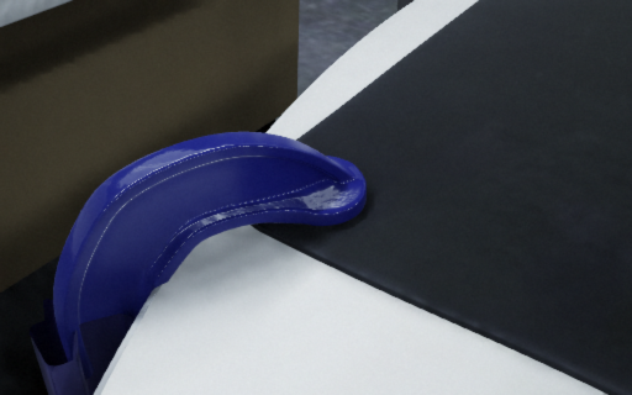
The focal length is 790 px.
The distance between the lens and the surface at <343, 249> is 21 centimeters.
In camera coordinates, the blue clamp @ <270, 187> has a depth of 22 centimeters.
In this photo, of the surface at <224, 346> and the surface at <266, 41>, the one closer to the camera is the surface at <224, 346>.
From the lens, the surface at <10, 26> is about 49 centimeters away.
